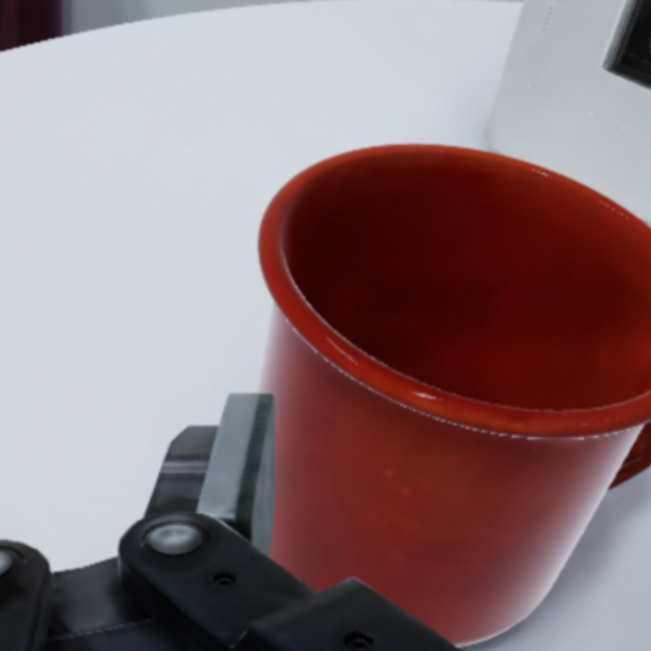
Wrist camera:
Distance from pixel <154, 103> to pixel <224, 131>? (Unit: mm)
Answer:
29 millimetres
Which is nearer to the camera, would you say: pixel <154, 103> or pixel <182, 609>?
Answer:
pixel <182, 609>
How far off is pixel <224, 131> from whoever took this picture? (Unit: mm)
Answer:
388 millimetres
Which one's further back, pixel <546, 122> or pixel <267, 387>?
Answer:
pixel <546, 122>
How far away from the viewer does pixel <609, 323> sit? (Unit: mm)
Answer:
233 millimetres
